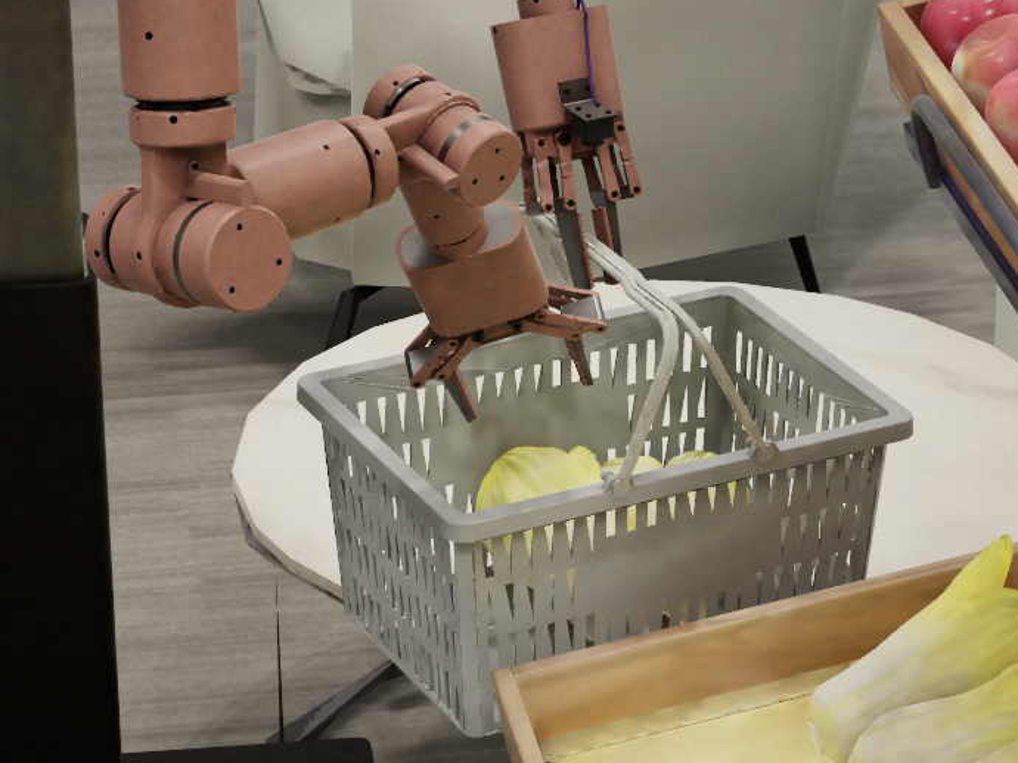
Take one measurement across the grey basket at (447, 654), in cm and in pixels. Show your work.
Actual size ≈ 40.7 cm
Edges: (339, 566), (835, 357)
Size in the image = √((835 − 339)² + (566 − 357)²) = 538 px
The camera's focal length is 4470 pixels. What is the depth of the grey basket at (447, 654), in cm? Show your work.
Depth = focal length × actual size ÷ size in the image = 4470 × 40.7 ÷ 538 = 338.2 cm
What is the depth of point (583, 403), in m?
3.463
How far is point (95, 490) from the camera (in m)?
3.240
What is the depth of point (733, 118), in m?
5.147
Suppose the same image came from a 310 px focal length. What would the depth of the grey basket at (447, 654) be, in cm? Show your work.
Depth = focal length × actual size ÷ size in the image = 310 × 40.7 ÷ 538 = 23.5 cm
